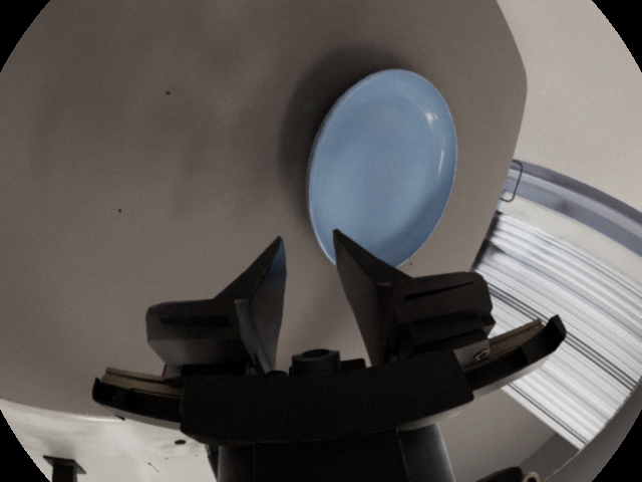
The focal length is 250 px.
Q: lateral offset of the blue plate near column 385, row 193 from the end effector's fingertips. I need it in centimetres. Format: JSON Use signs: + is right. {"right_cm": 8.1}
How much more must the gripper move forward for its fingers to be level with the blue plate? I need it in centimetres. Format: JSON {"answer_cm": 10.6}
Which would be closer to the fingertips, point column 450, row 200 or point column 175, row 101? Format: JSON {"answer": "point column 175, row 101"}
